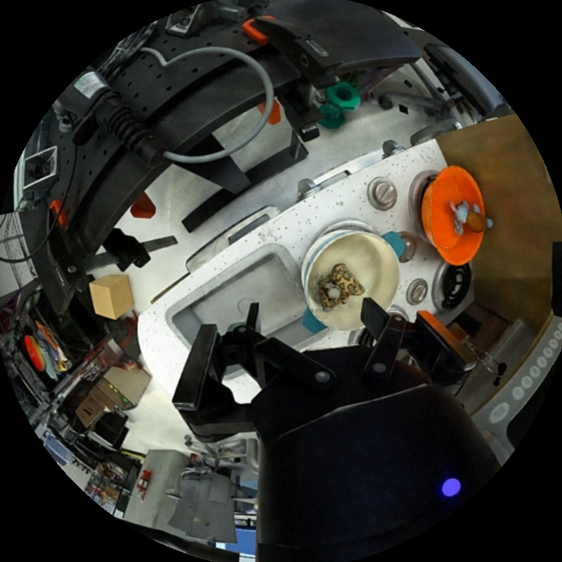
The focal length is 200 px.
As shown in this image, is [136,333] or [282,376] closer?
[282,376]

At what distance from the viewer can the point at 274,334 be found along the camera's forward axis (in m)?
0.394

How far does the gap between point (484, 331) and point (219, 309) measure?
1.882 feet

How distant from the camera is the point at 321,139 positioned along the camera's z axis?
2.281ft

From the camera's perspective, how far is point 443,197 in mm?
236

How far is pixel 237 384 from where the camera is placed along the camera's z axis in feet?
1.205

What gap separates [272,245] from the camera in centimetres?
27.8

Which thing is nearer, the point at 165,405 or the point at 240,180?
the point at 240,180

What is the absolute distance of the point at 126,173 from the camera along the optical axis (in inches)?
4.59

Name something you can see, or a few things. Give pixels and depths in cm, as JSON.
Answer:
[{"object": "chair", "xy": [211, 487], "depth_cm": 85.3}, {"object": "black cylinder", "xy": [151, 149], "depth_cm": 9.1}, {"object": "grey cable", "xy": [241, 145], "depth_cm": 10.7}, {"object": "open carton", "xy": [129, 383], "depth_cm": 90.0}, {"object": "tan cube", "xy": [116, 298], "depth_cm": 76.1}]

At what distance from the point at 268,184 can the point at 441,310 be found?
2.449 ft

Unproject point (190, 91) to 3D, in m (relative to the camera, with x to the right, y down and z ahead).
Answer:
(-0.072, -0.150, 0.095)

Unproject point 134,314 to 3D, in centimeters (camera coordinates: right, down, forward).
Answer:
(-84.7, 19.2, 92.2)

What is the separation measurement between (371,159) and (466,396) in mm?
496

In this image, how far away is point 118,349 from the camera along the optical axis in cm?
103.0

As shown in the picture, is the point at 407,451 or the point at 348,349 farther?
the point at 348,349

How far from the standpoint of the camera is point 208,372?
0.078 m

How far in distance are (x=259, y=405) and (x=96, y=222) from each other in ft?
0.682
